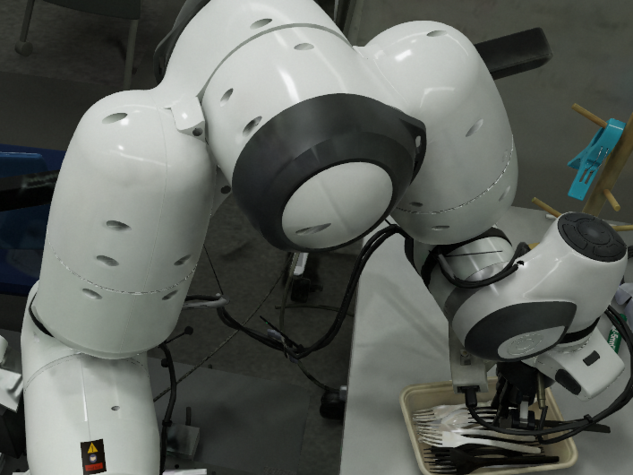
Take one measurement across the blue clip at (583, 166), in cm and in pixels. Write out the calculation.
Physical size ≈ 12.2 cm
Edge pixels: (567, 194), (613, 118)
Size in the image = √((613 − 567)² + (194 − 118)²) = 89 px
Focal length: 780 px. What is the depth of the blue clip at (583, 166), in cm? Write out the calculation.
Depth = focal length × physical size ÷ size in the image = 780 × 12.2 ÷ 89 = 106.9 cm
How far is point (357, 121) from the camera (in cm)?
42.5
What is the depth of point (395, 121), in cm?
44.8
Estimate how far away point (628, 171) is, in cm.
200.7
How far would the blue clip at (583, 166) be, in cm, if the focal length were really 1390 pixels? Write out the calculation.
Depth = focal length × physical size ÷ size in the image = 1390 × 12.2 ÷ 89 = 190.5 cm
